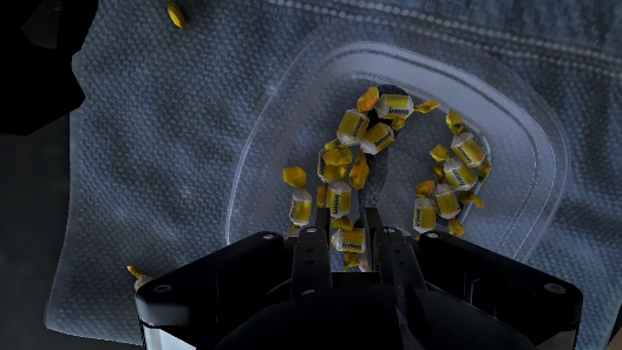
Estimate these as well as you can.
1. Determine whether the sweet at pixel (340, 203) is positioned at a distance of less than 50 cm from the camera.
Yes
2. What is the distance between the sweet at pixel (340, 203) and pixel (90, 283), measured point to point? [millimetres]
About 192 mm
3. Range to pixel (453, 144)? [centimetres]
About 21.0 cm
